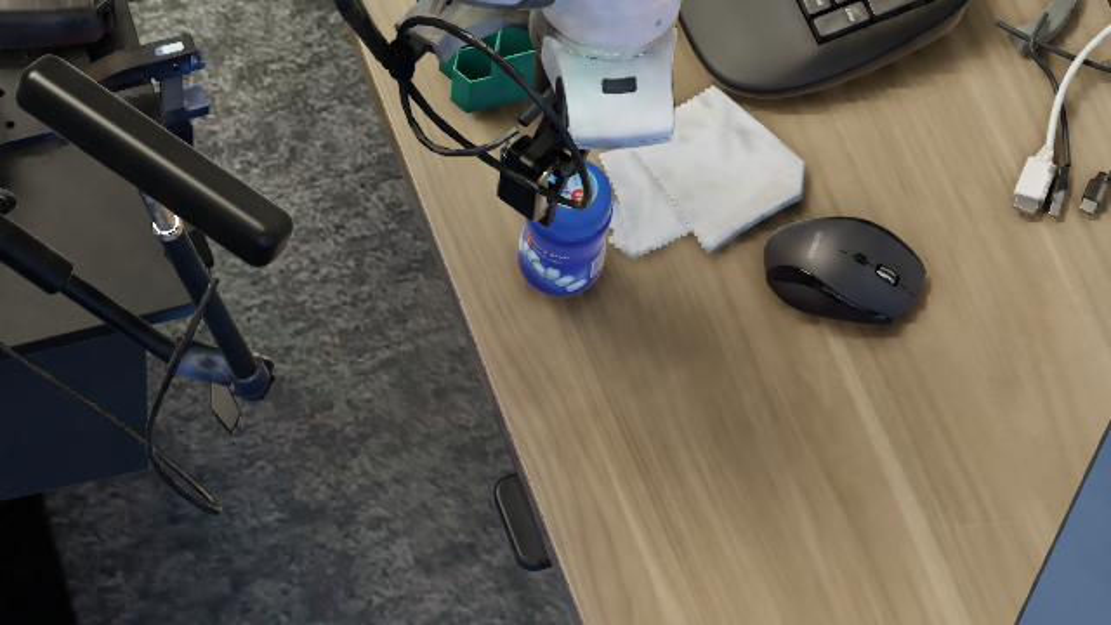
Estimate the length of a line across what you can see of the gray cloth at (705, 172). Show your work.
Physical span ≈ 12.9 cm
Edges: (614, 229), (770, 133)
Apparent span = √((770 − 614)² + (229 − 133)²) = 183 px
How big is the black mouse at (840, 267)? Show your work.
Physical span ≈ 11.0 cm
Edges: (762, 254), (923, 281)
Apparent span = √((923 − 762)² + (281 − 254)²) = 163 px
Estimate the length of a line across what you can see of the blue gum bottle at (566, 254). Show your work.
Physical span ≈ 6.1 cm
Edges: (517, 262), (605, 248)
Apparent span = √((605 − 517)² + (262 − 248)²) = 89 px
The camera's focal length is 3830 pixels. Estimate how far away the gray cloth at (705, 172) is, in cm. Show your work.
Distance from the camera = focal length × physical span ÷ apparent span = 3830 × 12.9 ÷ 183 = 270.0 cm
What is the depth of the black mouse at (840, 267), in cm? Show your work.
Distance from the camera = focal length × physical span ÷ apparent span = 3830 × 11.0 ÷ 163 = 258.5 cm
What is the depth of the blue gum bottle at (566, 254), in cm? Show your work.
Distance from the camera = focal length × physical span ÷ apparent span = 3830 × 6.1 ÷ 89 = 262.5 cm
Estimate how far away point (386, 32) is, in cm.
264.2
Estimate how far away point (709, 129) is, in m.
2.61
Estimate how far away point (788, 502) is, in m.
2.50
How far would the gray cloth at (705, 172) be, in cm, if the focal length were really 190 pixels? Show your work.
Distance from the camera = focal length × physical span ÷ apparent span = 190 × 12.9 ÷ 183 = 13.4 cm
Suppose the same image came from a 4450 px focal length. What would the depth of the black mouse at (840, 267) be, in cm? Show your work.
Distance from the camera = focal length × physical span ÷ apparent span = 4450 × 11.0 ÷ 163 = 300.3 cm
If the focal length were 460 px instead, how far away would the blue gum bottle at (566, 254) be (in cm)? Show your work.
Distance from the camera = focal length × physical span ÷ apparent span = 460 × 6.1 ÷ 89 = 31.5 cm
